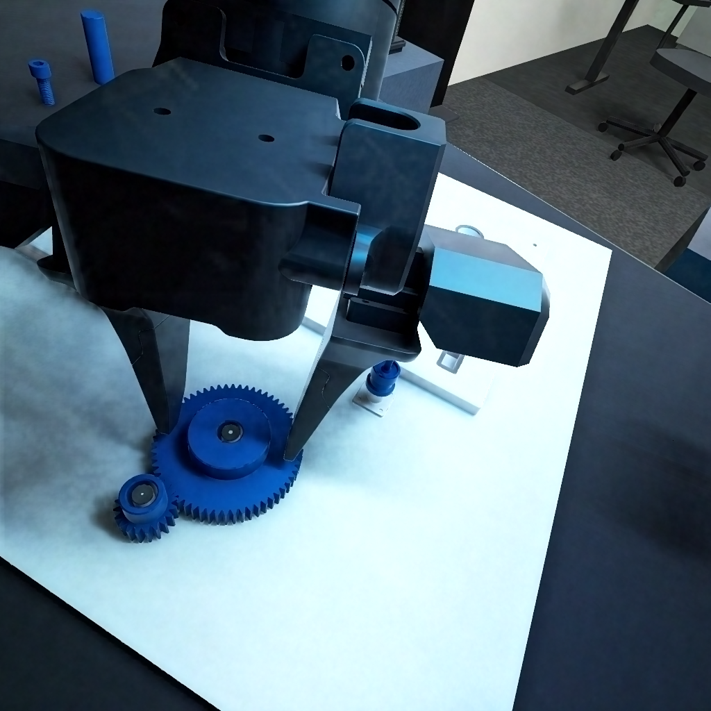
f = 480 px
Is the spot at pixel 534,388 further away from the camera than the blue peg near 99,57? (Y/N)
N
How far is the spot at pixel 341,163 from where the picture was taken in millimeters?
83
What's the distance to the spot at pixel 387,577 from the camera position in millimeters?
191
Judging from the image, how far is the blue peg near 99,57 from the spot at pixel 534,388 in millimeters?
419
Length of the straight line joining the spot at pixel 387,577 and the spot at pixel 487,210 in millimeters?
298
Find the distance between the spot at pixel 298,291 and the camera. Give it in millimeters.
92
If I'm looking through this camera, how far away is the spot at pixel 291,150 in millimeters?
90
